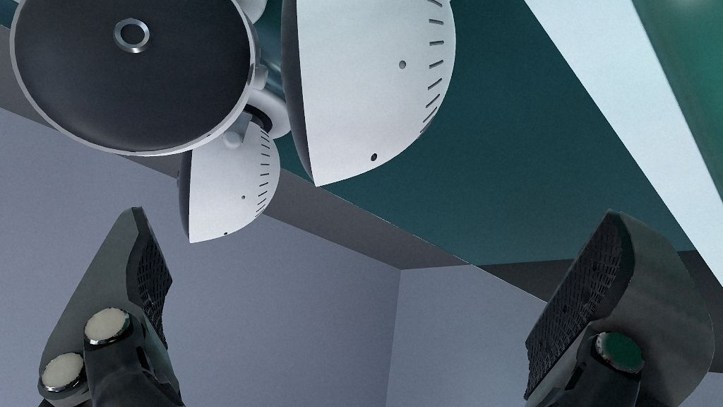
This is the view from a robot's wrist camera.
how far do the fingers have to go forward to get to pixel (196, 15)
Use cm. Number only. 12
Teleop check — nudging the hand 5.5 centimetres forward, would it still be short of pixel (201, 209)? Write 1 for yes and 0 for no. 1
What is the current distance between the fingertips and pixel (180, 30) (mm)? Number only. 147
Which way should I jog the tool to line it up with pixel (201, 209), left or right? left
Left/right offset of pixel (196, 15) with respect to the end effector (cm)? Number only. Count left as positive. 9
